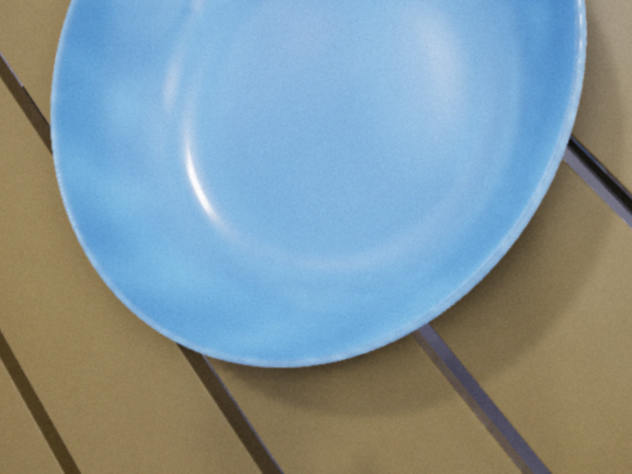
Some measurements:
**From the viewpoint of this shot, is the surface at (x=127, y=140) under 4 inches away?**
no

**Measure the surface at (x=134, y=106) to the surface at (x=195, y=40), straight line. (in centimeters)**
~2.6 centimeters

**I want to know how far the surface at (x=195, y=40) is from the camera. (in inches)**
The surface at (x=195, y=40) sits about 8.3 inches away.

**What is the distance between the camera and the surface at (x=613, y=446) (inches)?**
Estimated at 6.2 inches.

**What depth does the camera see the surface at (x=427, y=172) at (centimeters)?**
That's 18.0 centimeters.

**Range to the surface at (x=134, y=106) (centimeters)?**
I'd estimate 20.8 centimeters.

